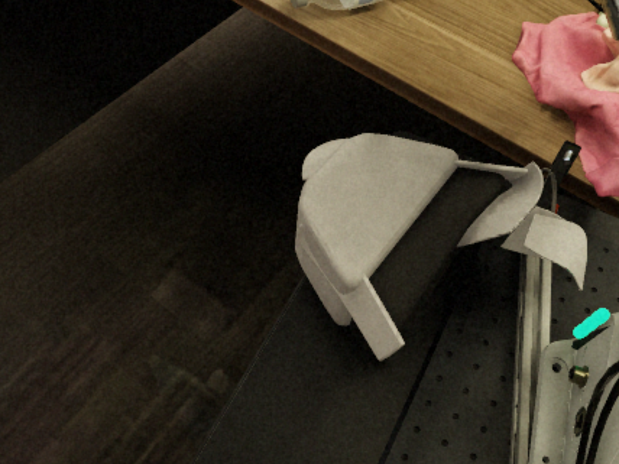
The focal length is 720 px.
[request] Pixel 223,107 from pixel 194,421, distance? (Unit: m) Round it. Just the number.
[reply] 0.7
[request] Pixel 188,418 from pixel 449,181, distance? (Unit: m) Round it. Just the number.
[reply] 0.9
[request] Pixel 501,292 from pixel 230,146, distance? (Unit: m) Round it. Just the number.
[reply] 1.1
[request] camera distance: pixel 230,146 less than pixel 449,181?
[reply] No.
